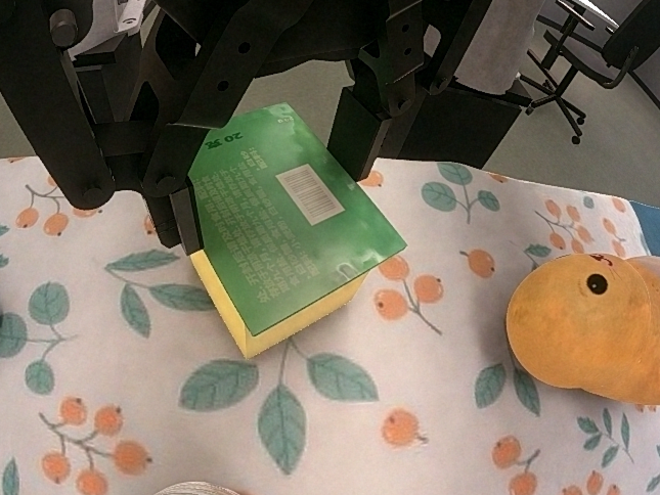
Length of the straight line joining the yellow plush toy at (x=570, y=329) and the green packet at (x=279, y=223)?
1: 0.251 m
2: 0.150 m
2
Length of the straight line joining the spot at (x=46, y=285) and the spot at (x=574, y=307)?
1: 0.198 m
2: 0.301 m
2
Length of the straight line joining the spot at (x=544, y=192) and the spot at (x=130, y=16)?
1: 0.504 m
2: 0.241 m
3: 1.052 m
1
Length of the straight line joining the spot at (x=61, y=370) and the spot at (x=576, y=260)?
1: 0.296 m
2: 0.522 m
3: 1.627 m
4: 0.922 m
1
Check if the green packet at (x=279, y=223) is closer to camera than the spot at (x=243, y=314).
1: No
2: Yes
1
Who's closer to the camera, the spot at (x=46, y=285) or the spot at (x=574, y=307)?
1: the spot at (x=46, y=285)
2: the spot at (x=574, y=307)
2
